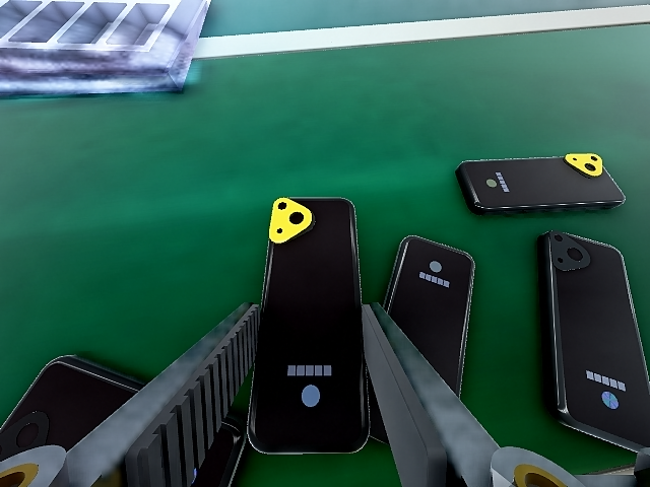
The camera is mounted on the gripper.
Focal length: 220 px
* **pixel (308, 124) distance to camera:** 19.8 centimetres
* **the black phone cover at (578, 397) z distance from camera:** 10.8 centimetres
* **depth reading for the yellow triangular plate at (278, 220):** 11.5 centimetres
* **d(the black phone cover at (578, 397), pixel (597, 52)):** 37.7 centimetres
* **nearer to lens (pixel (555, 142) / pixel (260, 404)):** pixel (260, 404)
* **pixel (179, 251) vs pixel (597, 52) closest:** pixel (179, 251)
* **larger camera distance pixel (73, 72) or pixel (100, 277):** pixel (73, 72)
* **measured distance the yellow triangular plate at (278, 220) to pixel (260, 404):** 8.1 centimetres
